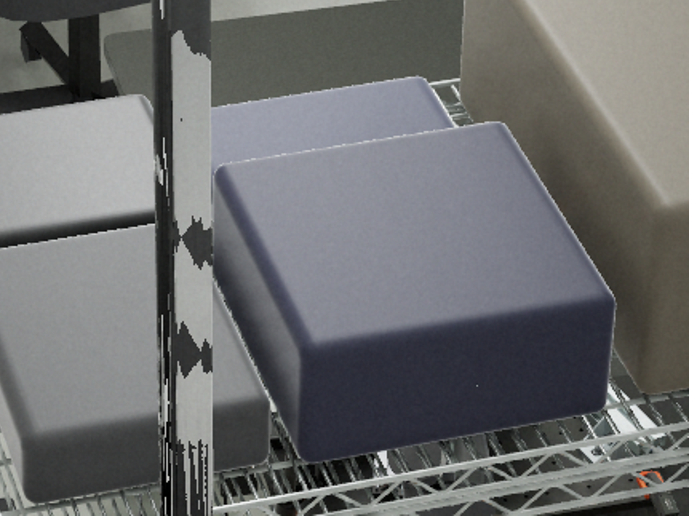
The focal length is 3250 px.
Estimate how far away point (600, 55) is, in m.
2.704
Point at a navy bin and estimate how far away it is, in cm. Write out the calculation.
Pixel: (480, 275)
Edges: (235, 319), (588, 256)
Size in pixels = √((588 − 235)² + (319 − 256)²) = 359 px
Physical size ≈ 29.6 cm
Distance from the camera = focal length × physical size / size in pixels = 3250 × 29.6 / 359 = 268.0 cm
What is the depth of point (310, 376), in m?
2.511
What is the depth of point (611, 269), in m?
2.650
